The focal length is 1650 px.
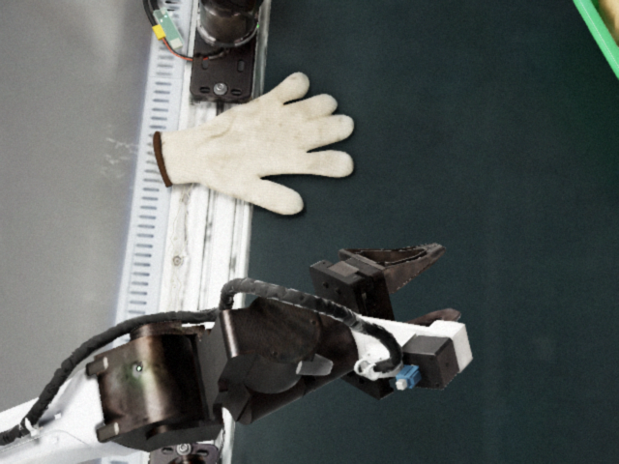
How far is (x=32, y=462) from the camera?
1.239 metres

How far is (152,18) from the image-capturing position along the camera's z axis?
74.79 inches

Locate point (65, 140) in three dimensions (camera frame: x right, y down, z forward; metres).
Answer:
(-0.272, -0.102, 1.837)

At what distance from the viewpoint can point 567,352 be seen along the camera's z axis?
1758 mm

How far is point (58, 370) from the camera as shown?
1216 mm

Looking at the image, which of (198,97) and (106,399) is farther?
(198,97)

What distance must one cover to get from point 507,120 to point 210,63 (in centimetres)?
34.2

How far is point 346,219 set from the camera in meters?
1.813

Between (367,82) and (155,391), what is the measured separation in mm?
770

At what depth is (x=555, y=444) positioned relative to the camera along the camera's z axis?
1715mm

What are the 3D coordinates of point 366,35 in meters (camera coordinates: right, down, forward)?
(0.066, -0.228, 1.914)

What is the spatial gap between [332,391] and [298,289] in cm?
12.1

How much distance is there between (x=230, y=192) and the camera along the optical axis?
180.2 centimetres

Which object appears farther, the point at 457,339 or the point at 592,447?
the point at 592,447

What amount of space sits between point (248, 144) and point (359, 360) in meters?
0.650

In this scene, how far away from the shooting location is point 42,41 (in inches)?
74.36

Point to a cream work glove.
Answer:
(263, 123)

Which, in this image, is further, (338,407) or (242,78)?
(242,78)
